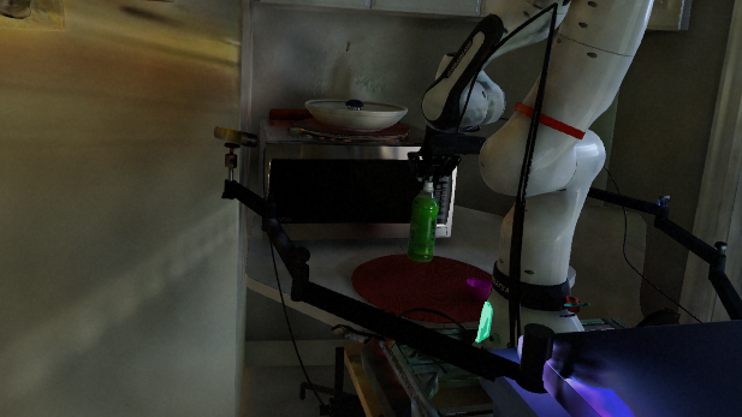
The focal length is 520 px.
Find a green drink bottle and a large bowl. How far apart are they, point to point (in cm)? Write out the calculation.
Green drink bottle: at (427, 206), depth ≈ 127.9 cm
Large bowl: at (345, 120), depth ≈ 154.7 cm
Offset across the image ≈ 29.5 cm
Depth offset = 154.7 - 127.9 = 26.8 cm
Straight-line distance = sqrt(offset across the image^2 + depth offset^2) = sqrt(29.5^2 + 26.8^2) = 39.9 cm
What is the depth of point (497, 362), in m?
0.587
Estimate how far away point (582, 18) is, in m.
0.727
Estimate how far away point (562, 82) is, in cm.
75.2
